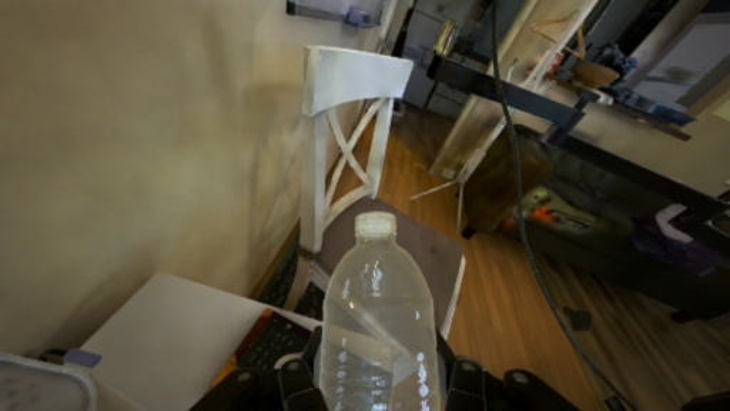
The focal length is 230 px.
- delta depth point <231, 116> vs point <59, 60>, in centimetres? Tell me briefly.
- About 22.9 cm further away.
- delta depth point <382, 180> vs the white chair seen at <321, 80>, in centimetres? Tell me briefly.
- About 155.9 cm further away.
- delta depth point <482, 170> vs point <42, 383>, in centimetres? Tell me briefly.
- About 165.0 cm further away.
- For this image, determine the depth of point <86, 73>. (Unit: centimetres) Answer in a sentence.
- The camera is 20.0 cm from point <86, 73>.
